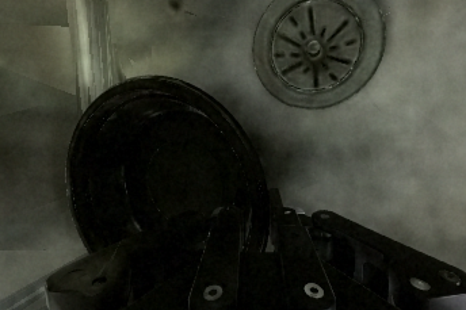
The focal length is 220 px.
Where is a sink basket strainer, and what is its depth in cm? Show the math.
Position in the image: (331, 31)
Edges: (270, 45), (361, 45)
Apparent span = 361 - 270 = 91 px
Real span ≈ 8.2 cm
Depth = focal length * real span / apparent span = 220 * 8.2 / 91 = 19.8 cm
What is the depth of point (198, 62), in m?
0.230
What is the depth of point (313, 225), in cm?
10.4
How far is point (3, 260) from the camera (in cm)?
19.6
